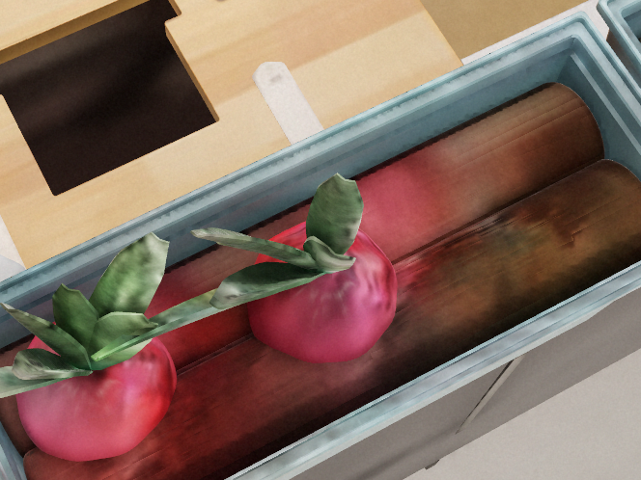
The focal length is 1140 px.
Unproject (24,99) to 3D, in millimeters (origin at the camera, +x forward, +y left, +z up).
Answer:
(697, 182, 86)

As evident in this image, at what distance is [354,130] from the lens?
1.319ft

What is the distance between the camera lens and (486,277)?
0.398 metres

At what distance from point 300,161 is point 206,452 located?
0.342 feet

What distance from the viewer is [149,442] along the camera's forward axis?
14.67 inches

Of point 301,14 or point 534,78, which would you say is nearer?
point 534,78

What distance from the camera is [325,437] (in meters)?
0.362

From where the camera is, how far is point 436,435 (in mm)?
879

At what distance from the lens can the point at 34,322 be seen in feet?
1.018

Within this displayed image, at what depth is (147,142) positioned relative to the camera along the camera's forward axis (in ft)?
2.717

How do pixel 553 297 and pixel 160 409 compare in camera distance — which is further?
pixel 553 297

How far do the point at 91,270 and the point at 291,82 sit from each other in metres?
0.237

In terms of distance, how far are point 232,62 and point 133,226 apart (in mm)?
233

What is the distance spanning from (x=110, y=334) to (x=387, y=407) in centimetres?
9.3

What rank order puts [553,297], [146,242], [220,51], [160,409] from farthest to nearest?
[220,51] → [553,297] → [160,409] → [146,242]

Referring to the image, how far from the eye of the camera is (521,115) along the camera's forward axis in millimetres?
423

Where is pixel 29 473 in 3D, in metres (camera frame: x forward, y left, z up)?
(0.371, 0.095, -0.076)
